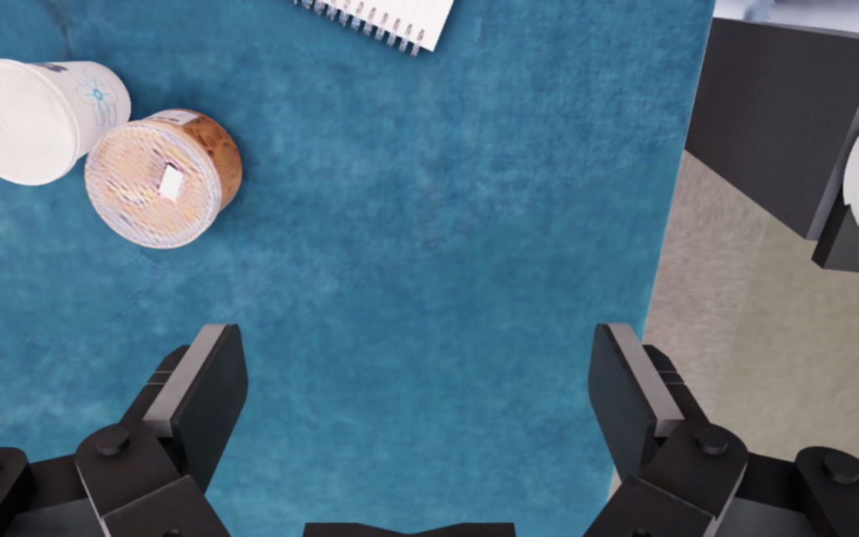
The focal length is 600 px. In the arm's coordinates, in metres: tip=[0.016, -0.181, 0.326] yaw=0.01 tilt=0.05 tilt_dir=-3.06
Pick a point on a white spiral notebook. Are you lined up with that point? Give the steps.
White spiral notebook: pixel (424, 20)
Spot straight below the gripper: (444, 112)
Offset right in the image ≈ -0.013 m
Offset up in the image ≈ 0.060 m
Image right, in the arm's axes = (cos(yaw), sin(yaw)) = (cos(0.01), sin(0.01)) = (1.000, 0.010)
Image up, in the arm's axes = (-sin(yaw), cos(yaw)) = (-0.010, 1.000)
Move = offset right × image right + offset up × image up = -0.013 × (1.000, 0.010) + 0.060 × (-0.010, 1.000) = (-0.014, 0.060) m
Goal = tip + move = (0.016, -0.181) + (-0.014, 0.060) = (0.002, -0.121) m
Distance to move = √((-0.014)² + 0.060²) = 0.062 m
Lined up (within 0.02 m)? 0.062 ≥ 0.02, so no
